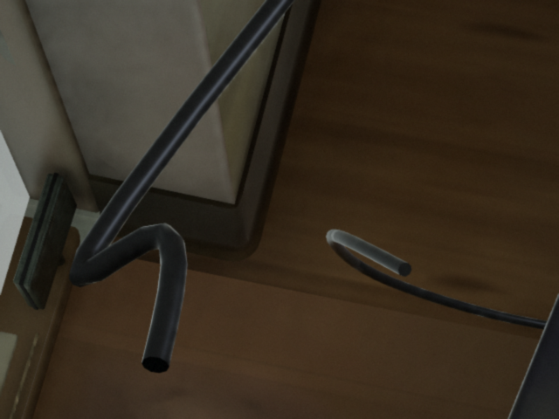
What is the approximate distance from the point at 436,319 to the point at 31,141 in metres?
0.393

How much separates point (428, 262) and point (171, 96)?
374 mm

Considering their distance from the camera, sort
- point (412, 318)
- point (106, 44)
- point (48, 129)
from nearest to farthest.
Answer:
1. point (106, 44)
2. point (48, 129)
3. point (412, 318)

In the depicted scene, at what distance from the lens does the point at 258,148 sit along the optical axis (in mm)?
1591

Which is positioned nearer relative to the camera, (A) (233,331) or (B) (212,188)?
(B) (212,188)

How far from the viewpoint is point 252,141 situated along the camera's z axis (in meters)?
1.565

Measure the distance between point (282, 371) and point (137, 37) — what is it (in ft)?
1.418

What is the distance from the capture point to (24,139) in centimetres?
150.2

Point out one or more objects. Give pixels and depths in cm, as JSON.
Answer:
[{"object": "grey rectangular panel", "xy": [43, 265], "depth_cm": 153.7}]

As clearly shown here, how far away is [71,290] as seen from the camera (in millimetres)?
1639

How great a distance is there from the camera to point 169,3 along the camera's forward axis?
121.6 cm

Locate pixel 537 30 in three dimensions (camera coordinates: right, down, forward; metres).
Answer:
(0.243, -0.168, 1.717)

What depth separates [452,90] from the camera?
1.698 meters

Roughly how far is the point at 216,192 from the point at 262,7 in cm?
118.7

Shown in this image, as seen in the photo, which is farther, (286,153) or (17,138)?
(286,153)

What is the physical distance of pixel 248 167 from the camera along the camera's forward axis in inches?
61.35

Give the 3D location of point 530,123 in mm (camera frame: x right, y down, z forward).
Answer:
(232, -79, 1683)

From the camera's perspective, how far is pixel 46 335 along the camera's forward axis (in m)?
1.606
